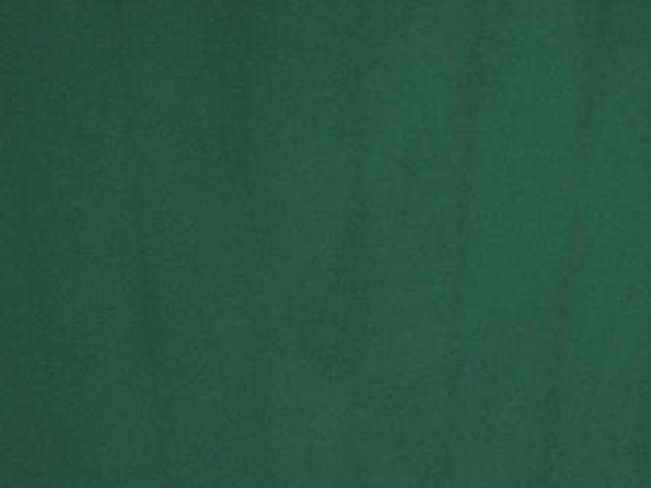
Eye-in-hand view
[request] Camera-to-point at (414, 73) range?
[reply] 74 millimetres
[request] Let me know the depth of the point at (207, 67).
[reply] 73 millimetres
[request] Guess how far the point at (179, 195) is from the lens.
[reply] 77 millimetres
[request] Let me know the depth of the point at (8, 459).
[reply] 77 millimetres
